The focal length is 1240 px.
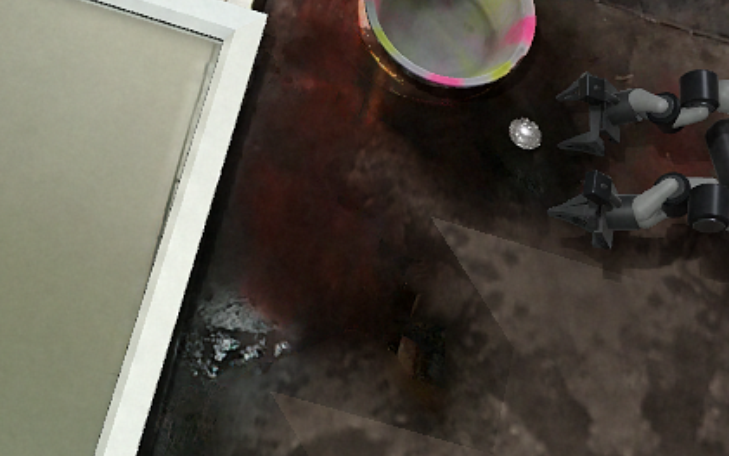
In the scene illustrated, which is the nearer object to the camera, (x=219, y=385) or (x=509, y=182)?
(x=219, y=385)

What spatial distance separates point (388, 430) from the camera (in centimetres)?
204.9

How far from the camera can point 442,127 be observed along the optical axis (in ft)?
7.429

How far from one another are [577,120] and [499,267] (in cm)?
34.2

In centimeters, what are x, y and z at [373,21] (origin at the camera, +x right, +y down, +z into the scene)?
(1.5, -36.1, 219.0)

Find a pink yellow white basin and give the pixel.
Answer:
(435,9)

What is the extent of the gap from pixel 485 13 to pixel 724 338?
29.30 inches

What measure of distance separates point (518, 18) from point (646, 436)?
0.784 metres

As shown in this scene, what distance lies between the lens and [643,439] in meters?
2.142

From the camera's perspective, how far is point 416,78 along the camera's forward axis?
2.254 m

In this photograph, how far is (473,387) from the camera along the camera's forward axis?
2107 mm

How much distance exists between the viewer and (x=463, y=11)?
7.690ft

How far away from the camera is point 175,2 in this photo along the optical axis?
2.076 m

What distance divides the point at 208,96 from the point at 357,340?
477 mm

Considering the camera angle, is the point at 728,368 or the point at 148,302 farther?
the point at 728,368

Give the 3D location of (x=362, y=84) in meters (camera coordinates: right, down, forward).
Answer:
(-0.004, -0.260, 2.259)

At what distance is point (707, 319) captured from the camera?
224.7 centimetres
